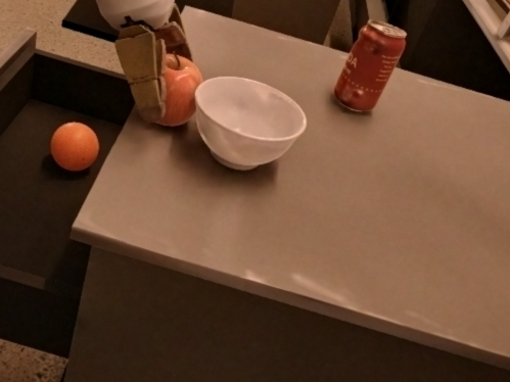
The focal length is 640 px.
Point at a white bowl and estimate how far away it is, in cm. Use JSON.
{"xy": [229, 111], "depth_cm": 77.3}
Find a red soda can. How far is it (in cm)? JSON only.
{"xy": [381, 39], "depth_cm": 84.8}
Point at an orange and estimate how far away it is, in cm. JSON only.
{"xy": [72, 147], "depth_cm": 99.0}
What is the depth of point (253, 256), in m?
0.62
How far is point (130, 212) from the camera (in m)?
0.63
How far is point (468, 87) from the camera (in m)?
1.70
